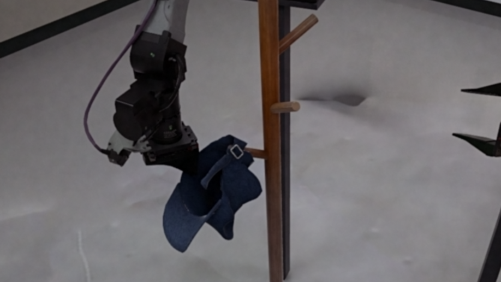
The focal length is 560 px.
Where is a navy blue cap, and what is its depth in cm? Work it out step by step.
Location: (235, 185)
Endpoints: (178, 251), (246, 142)
Span in pixels = √((246 − 178)² + (251 − 142)²) = 128 px
Physical span ≈ 23.7 cm
Depth = focal length × physical span ÷ span in pixels = 560 × 23.7 ÷ 128 = 103.7 cm
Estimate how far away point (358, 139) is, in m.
2.507
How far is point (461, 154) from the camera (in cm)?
241.0
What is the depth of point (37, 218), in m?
2.126
